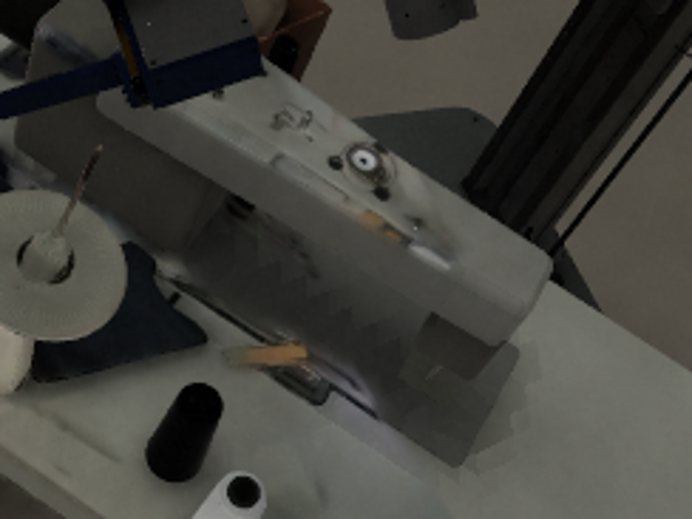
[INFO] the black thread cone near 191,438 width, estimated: 0.05m
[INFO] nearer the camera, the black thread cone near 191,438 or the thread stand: the thread stand
